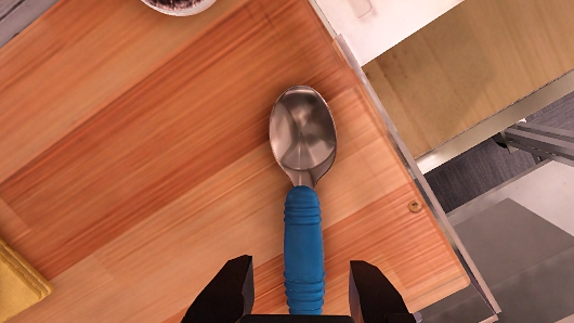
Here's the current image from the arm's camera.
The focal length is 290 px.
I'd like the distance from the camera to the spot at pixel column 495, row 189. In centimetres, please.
Approx. 49.5 cm
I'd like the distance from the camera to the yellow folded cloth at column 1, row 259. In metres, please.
Approx. 0.182 m
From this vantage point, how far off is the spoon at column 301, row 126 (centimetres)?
Approx. 14.9 cm
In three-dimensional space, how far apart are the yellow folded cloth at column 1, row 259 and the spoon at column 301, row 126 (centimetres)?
Approx. 19.0 cm
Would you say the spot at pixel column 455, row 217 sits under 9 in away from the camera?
Nope
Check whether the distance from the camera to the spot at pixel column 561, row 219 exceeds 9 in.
Yep
